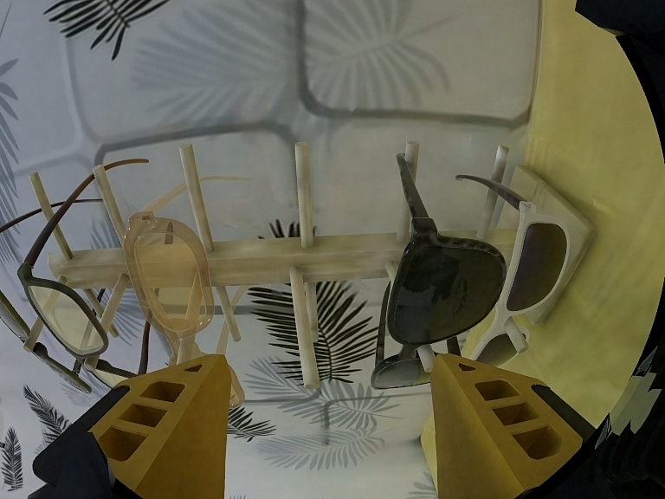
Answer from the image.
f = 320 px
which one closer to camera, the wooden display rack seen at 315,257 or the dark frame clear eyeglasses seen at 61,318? the dark frame clear eyeglasses
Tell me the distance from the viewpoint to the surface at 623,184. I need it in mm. around 134 mm
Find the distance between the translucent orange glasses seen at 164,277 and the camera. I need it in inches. around 5.2 in
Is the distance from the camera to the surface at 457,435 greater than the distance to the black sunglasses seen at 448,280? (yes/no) no
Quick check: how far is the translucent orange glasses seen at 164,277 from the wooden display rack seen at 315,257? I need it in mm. around 96 mm
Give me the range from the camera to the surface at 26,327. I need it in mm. around 118 mm
